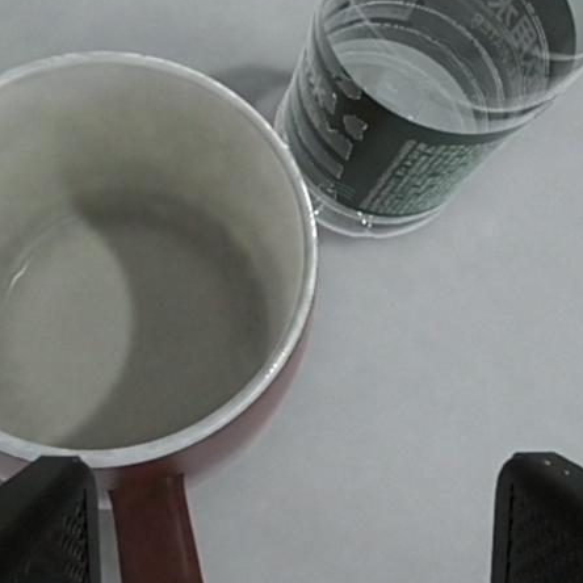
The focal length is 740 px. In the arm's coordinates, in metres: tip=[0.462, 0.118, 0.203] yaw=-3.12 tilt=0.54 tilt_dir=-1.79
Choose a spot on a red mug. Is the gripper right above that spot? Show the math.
Red mug: pixel (41, 272)
Going straight down, the gripper lands at: (211, 505)
Offset right in the image ≈ -0.051 m
Offset up in the image ≈ 0.062 m
Image right, in the arm's axes = (cos(yaw), sin(yaw)) = (cos(-3.12), sin(-3.12)) = (-1.000, -0.022)
Image up, in the arm's axes = (-sin(yaw), cos(yaw)) = (0.022, -1.000)
Move = offset right * image right + offset up * image up = -0.051 * (-1.000, -0.022) + 0.062 * (0.022, -1.000) = (0.052, -0.061) m
Goal = tip + move = (0.462, 0.118) + (0.052, -0.061) = (0.514, 0.057) m
Distance to move = sqrt(0.052^2 + (-0.061)^2) = 0.080 m
Lined up (within 0.02 m)? 0.080 >= 0.02, so no
